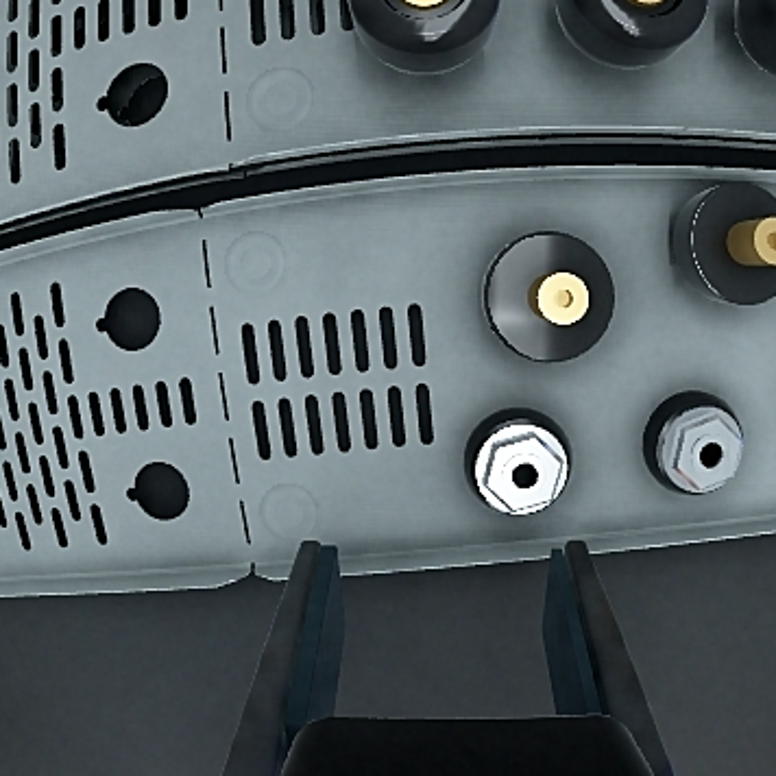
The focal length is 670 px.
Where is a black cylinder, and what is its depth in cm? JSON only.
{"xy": [559, 310], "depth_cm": 14.0}
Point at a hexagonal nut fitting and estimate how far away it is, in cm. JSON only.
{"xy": [528, 428], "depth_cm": 17.0}
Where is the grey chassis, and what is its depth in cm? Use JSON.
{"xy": [469, 376], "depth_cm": 17.6}
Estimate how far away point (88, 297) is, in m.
0.168
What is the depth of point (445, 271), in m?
0.168
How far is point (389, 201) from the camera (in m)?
0.162
